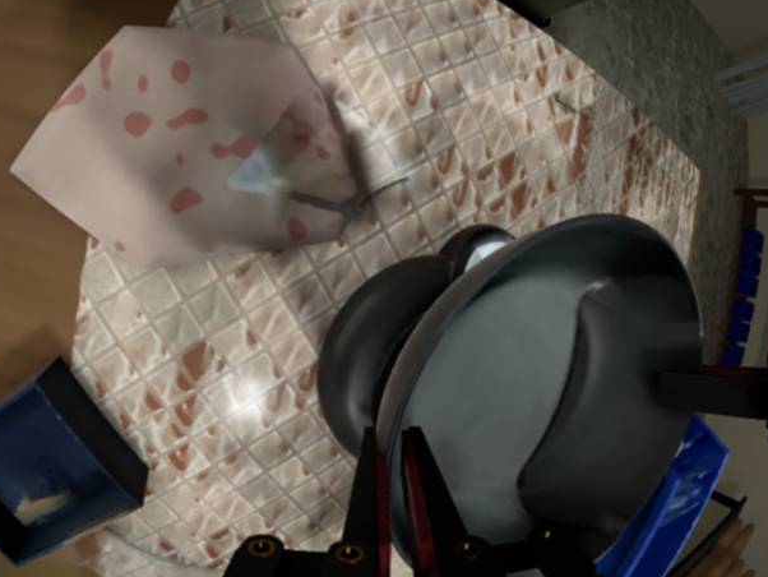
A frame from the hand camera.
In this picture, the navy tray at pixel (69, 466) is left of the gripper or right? left
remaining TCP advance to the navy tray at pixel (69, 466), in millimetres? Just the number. 34
